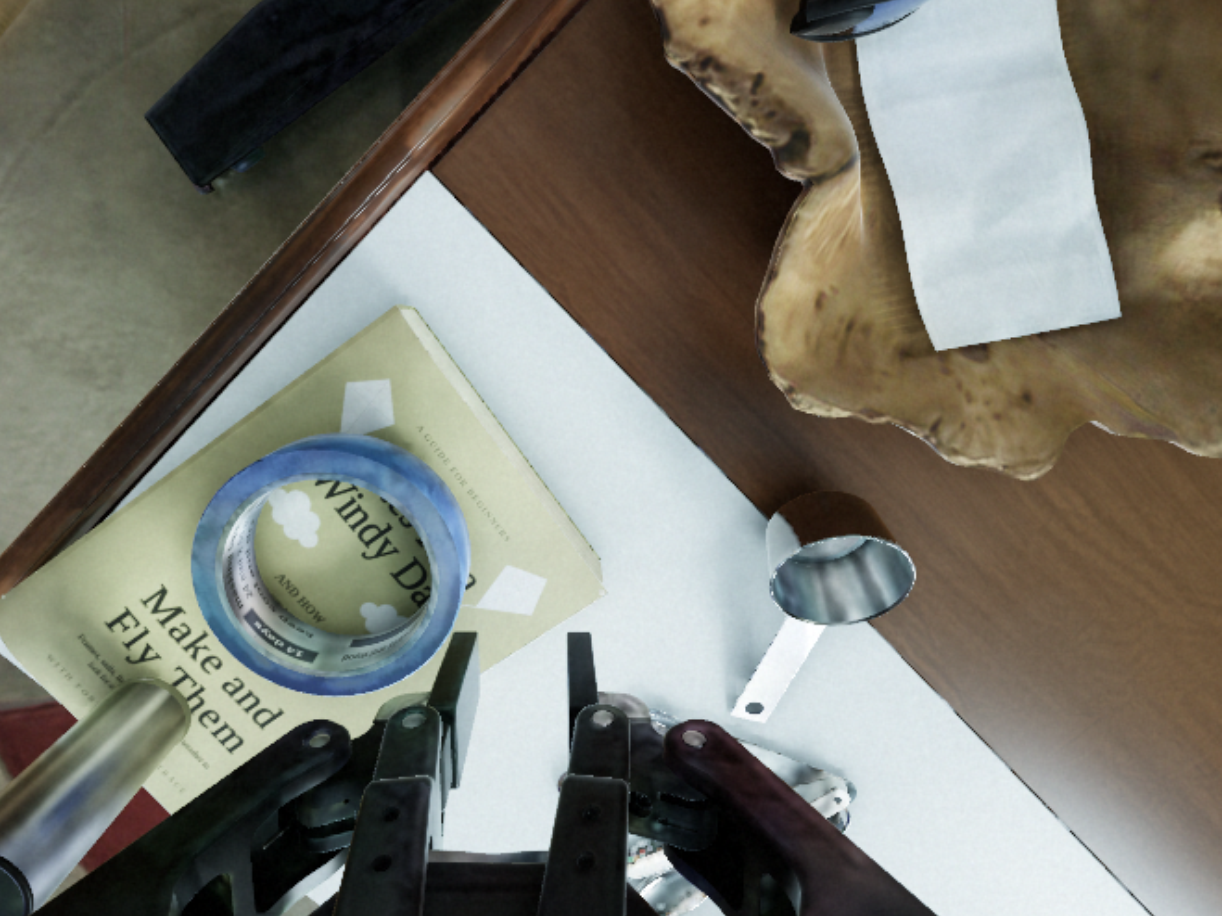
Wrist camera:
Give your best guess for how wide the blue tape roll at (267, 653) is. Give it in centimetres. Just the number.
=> 9.7
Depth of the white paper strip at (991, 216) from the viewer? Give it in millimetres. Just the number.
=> 219
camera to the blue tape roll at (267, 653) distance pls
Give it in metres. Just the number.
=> 0.211
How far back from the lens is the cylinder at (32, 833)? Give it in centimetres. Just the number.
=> 17.2
